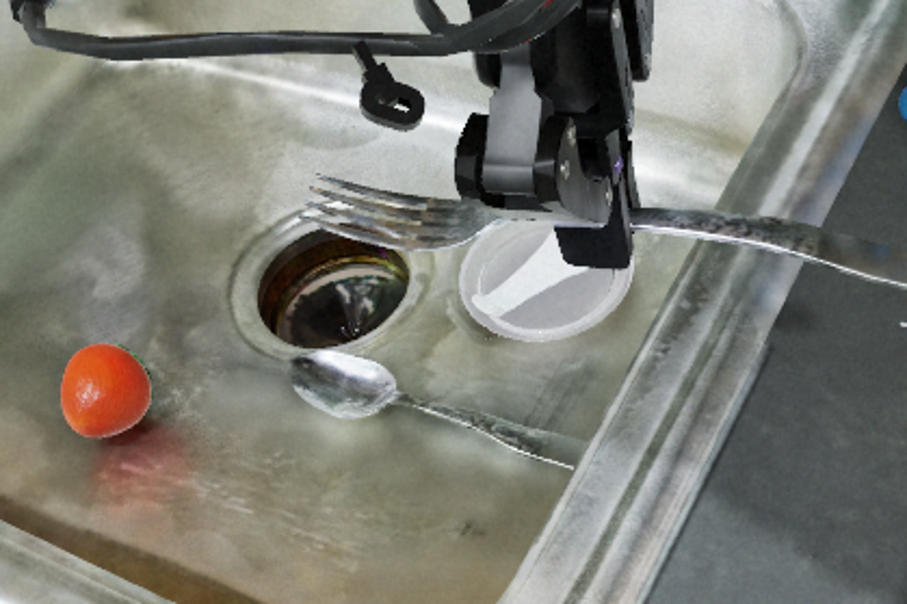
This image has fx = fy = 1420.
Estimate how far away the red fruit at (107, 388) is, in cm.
69.5
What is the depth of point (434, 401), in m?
0.680
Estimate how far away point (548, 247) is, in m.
0.733
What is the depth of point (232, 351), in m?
0.745
